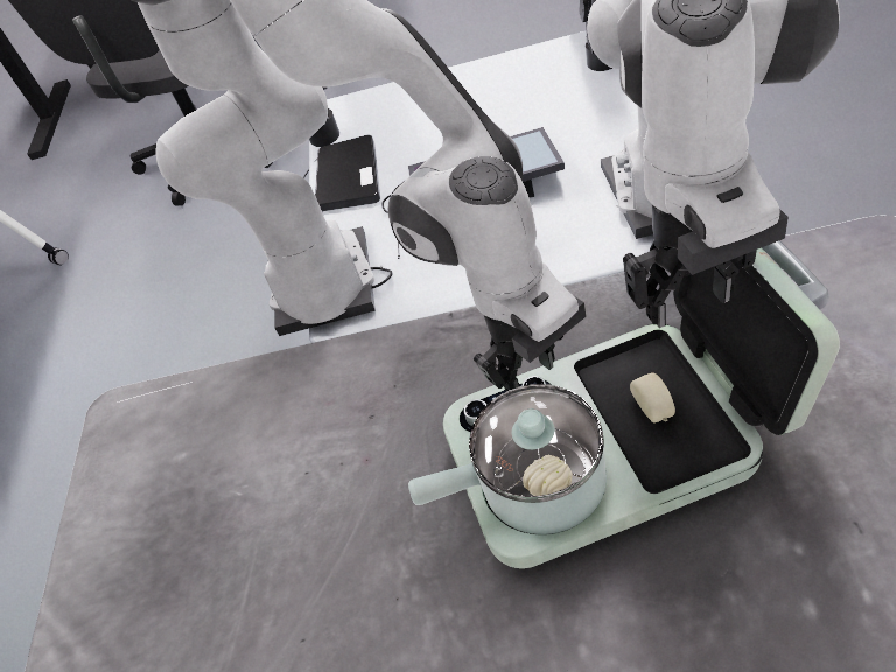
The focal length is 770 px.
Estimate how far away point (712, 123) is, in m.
0.61
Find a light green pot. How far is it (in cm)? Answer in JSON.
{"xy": [571, 509], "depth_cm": 88.4}
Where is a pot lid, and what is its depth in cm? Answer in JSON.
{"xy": [530, 449], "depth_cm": 87.5}
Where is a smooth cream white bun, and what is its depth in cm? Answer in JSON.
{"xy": [648, 390], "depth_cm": 97.7}
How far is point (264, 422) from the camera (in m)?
1.20
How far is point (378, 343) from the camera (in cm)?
125.6
